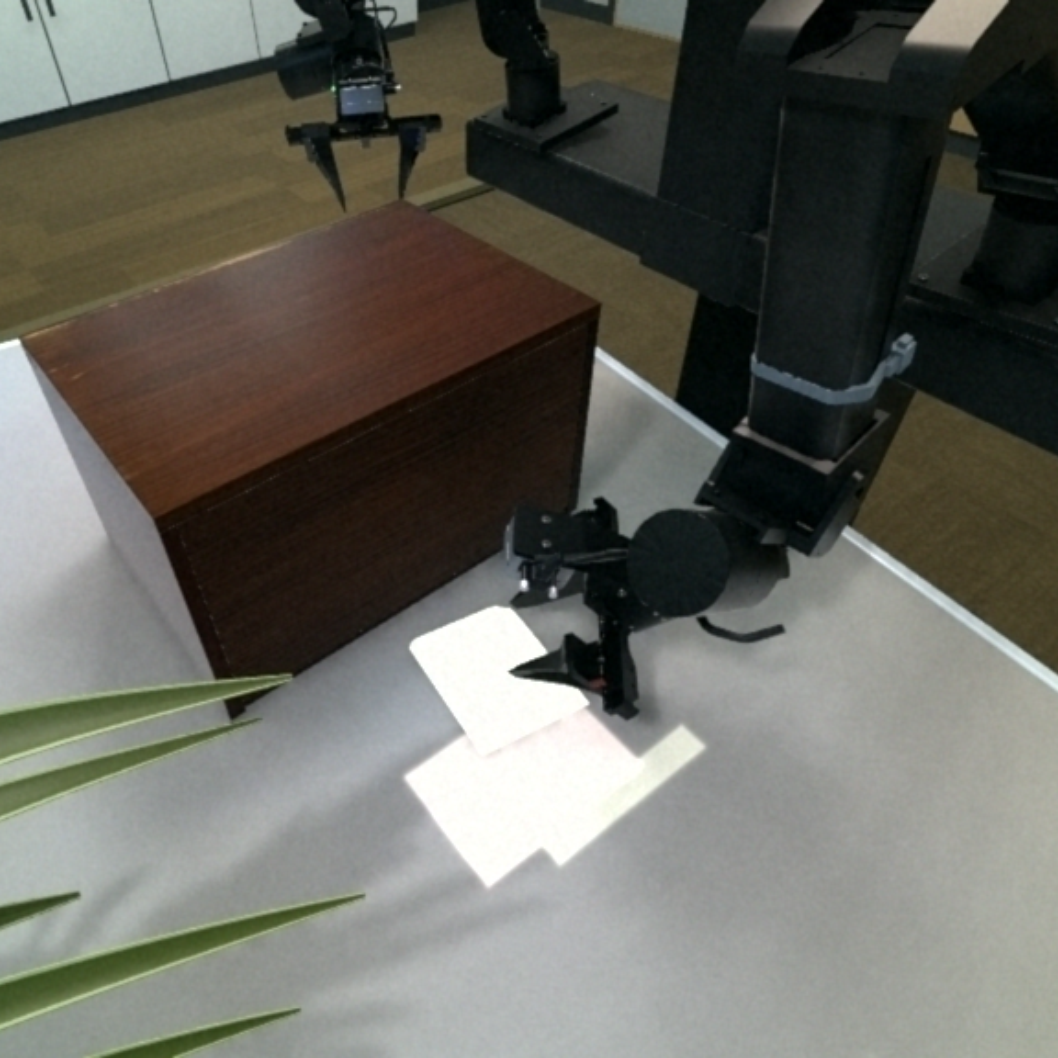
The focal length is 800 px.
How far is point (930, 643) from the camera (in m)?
0.612
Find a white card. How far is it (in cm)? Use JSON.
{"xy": [502, 711], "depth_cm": 58.6}
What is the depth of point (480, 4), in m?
0.816
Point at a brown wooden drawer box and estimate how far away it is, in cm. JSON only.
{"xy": [331, 506], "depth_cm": 52.8}
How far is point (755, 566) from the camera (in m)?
0.437
